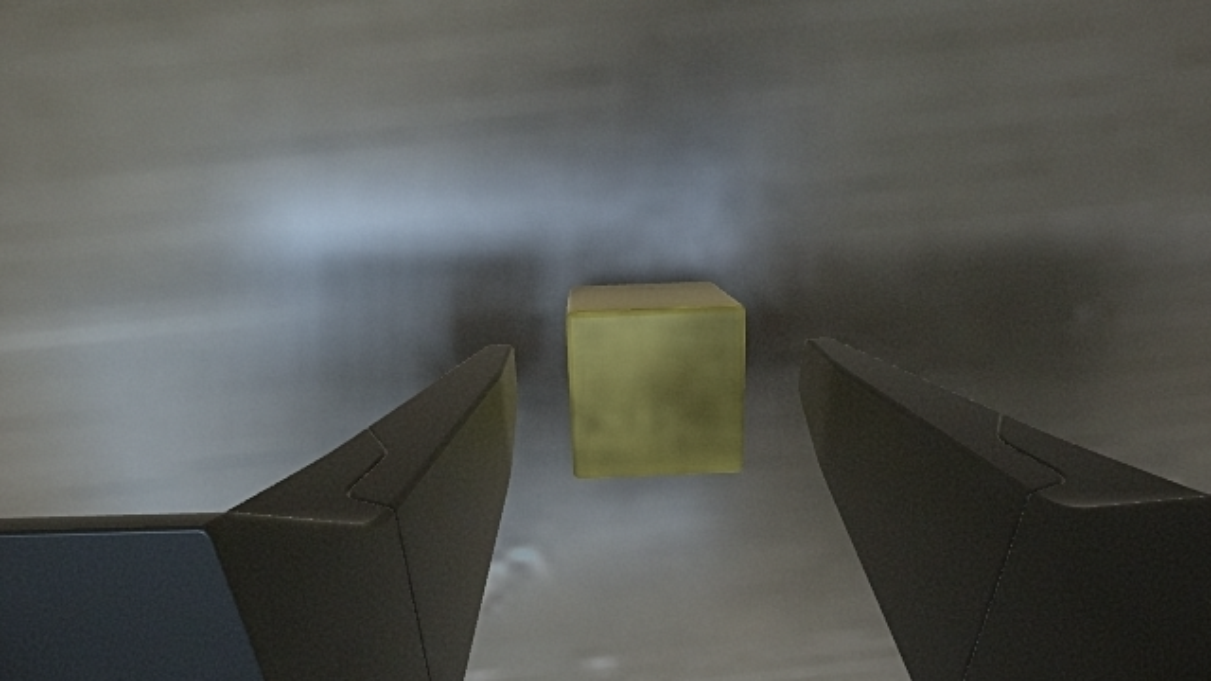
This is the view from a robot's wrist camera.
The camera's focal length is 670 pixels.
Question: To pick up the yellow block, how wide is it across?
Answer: 0.027 meters.

